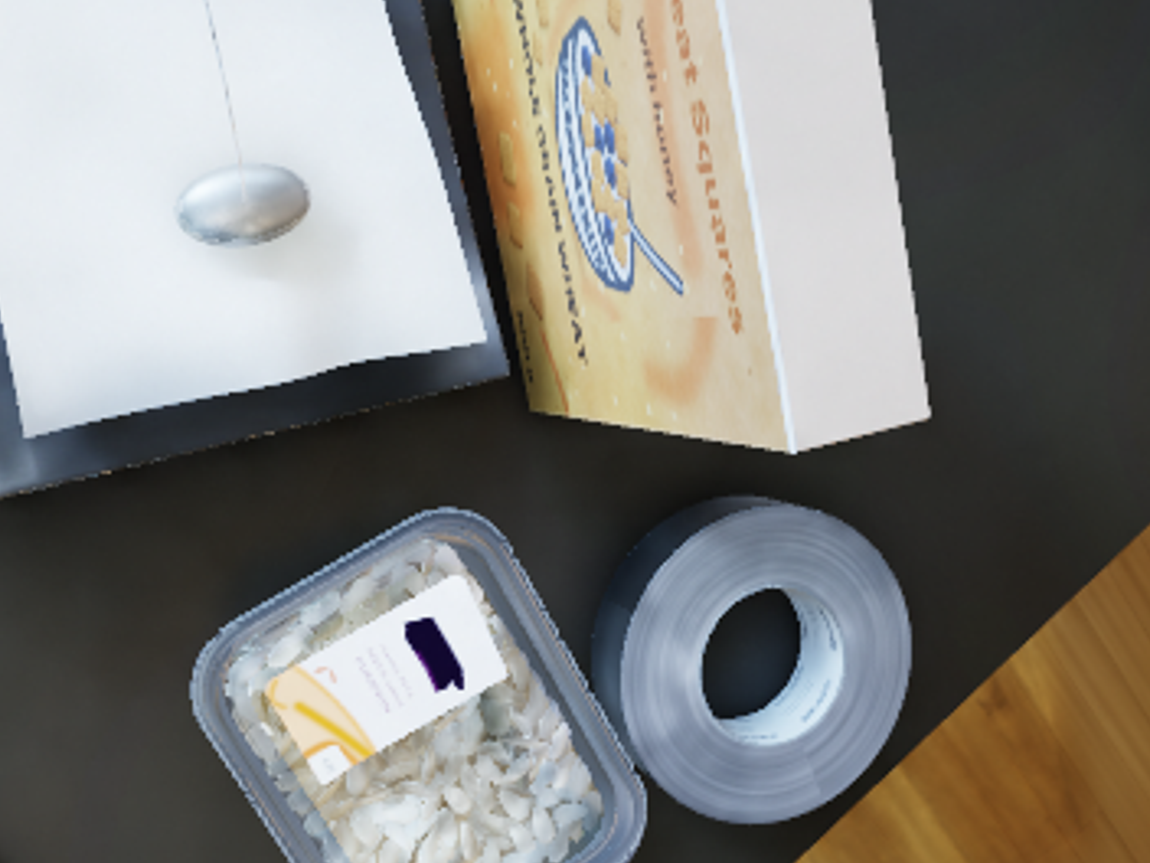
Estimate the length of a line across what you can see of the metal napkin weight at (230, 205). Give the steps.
Real size ≈ 4.5 cm
Edge pixels: (177, 205), (309, 205)
Size in the image = 309 − 177 = 132 px
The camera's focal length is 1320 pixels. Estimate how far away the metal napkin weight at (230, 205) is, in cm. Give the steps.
Depth = focal length × real size / size in the image = 1320 × 4.5 / 132 = 45.0 cm
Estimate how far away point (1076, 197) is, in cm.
75.4
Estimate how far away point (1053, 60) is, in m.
0.74
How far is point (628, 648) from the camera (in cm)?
60.8
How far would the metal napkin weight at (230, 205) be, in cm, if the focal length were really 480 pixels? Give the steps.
Depth = focal length × real size / size in the image = 480 × 4.5 / 132 = 16.4 cm
